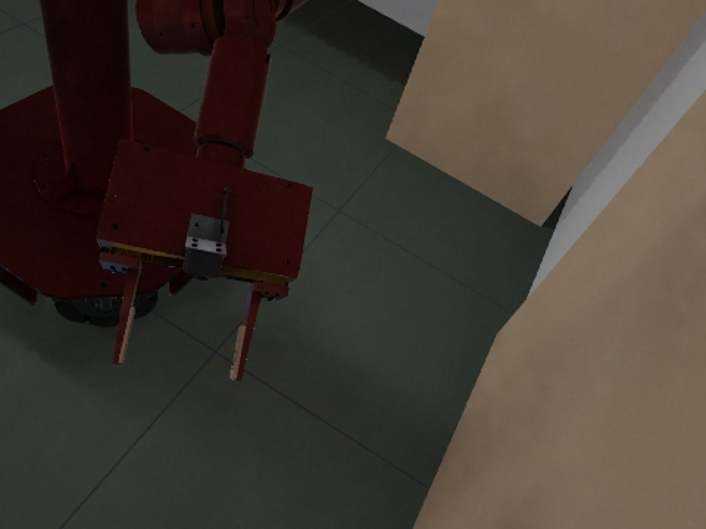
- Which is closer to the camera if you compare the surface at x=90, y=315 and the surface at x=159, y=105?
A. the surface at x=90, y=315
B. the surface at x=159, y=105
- A
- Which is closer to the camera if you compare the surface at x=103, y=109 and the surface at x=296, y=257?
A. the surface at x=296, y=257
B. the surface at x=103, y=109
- A
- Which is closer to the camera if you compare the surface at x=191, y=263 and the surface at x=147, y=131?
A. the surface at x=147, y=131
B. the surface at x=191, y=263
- B
